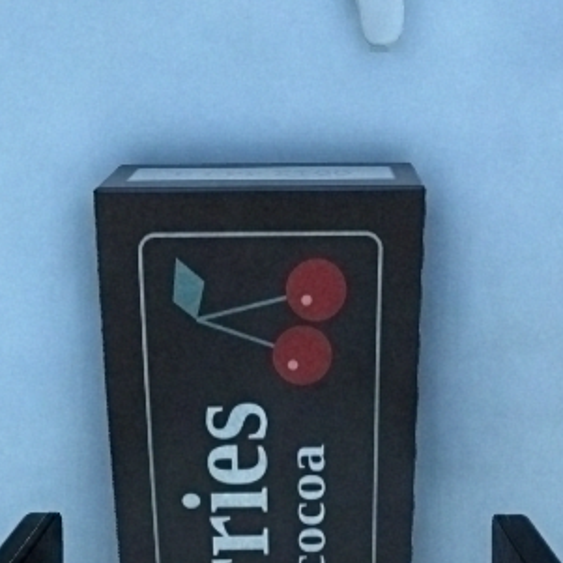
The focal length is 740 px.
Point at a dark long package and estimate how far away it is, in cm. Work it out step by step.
Pixel: (290, 545)
Endpoints: (106, 407), (416, 407)
Size in pixels = 416 - 106 = 310 px
Physical size ≈ 6.3 cm
Distance from the camera = focal length × physical size / size in pixels = 740 × 6.3 / 310 = 15.0 cm
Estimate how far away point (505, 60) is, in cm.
15.2
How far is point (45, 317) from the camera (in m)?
0.16
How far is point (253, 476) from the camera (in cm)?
15.4
